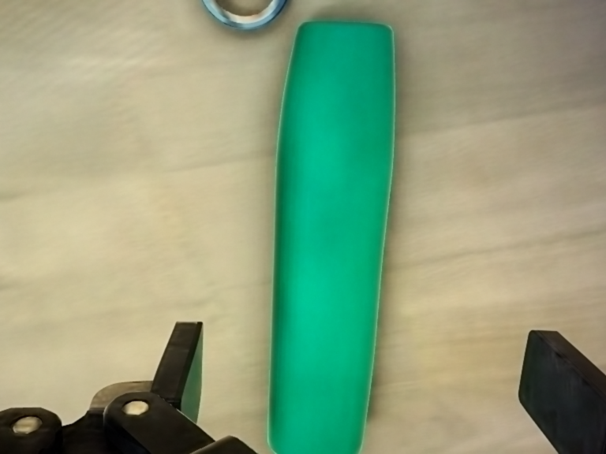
[INFO] foreground pick, the spot at pixel 72,57 vs the spot at pixel 402,428: the spot at pixel 72,57
[INFO] camera depth of the small blue tape roll at 264,17: 22.6 cm
[INFO] estimated depth of the spot at pixel 387,150: 22.6 cm
[INFO] the spot at pixel 326,422 depth from viewpoint: 25.9 cm
[INFO] the spot at pixel 585,9 z-depth: 23.8 cm
